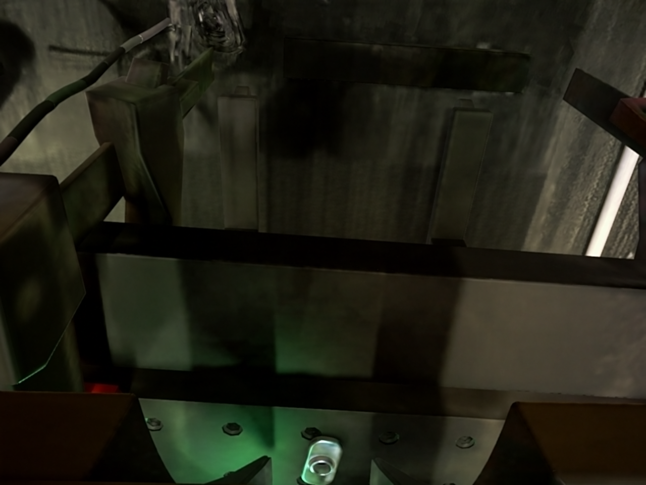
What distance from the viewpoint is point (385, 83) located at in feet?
2.778

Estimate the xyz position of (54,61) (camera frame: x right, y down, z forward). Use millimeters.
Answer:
(-504, -339, 920)

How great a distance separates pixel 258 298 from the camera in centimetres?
14.6

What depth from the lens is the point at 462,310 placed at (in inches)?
5.82

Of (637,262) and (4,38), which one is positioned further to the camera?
(4,38)

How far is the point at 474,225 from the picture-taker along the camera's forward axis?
109.9 cm

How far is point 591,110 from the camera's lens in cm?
28.5

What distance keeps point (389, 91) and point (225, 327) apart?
0.871 metres

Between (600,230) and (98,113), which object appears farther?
(600,230)

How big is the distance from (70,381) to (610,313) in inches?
6.12

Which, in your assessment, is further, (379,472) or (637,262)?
(637,262)

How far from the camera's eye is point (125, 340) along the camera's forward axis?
0.507 ft

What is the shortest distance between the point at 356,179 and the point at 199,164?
33.2 centimetres

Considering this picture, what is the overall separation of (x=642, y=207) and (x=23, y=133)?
0.827 feet

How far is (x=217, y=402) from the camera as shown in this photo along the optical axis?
0.499 ft

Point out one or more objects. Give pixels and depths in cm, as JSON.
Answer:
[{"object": "small metal fastener", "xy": [329, 451], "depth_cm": 16.0}]

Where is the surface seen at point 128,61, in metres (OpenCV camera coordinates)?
(-0.364, -0.339, 0.920)

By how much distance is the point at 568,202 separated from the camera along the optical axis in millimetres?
1069
